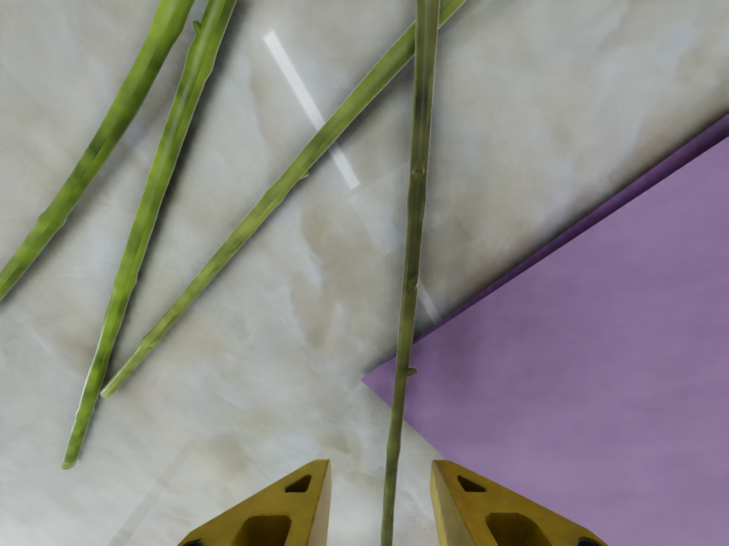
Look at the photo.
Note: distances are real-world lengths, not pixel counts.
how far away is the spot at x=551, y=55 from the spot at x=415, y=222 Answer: 5.8 centimetres
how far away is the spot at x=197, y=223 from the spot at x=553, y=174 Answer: 11.4 centimetres
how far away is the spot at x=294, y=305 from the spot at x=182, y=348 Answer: 5.3 centimetres
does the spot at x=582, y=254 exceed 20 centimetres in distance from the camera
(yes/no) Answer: no
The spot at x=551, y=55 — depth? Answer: 6.9 centimetres
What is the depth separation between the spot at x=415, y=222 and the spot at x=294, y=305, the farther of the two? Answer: 3.6 centimetres
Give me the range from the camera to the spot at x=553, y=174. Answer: 7.8 centimetres
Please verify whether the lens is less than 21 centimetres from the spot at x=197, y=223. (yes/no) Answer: yes
